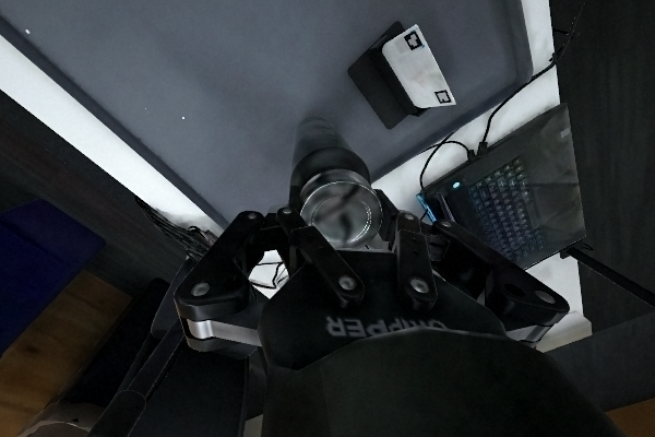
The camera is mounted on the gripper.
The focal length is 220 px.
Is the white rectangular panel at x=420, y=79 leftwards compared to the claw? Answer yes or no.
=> no
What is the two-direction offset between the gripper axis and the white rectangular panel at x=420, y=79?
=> right by 0.15 m and up by 0.08 m
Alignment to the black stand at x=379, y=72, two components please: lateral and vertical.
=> right by 0.11 m and up by 0.09 m
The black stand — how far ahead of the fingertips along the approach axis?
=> ~0.26 m
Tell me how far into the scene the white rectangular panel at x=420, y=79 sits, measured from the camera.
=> ~0.32 m
